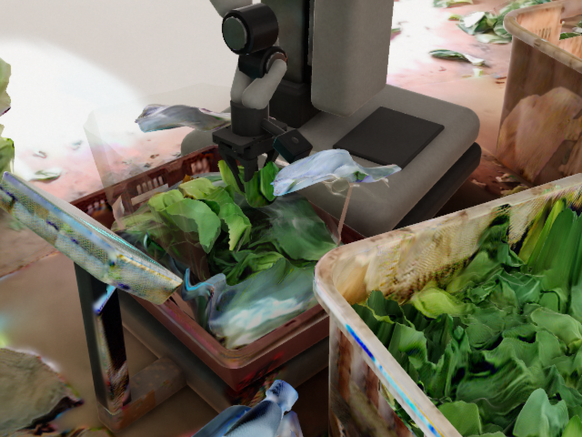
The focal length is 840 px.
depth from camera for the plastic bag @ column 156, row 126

1.3 m

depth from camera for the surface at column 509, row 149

1.9 m

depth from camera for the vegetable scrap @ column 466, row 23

2.7 m

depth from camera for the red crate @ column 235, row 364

1.2 m

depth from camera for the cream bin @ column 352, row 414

1.2 m

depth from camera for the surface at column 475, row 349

1.1 m

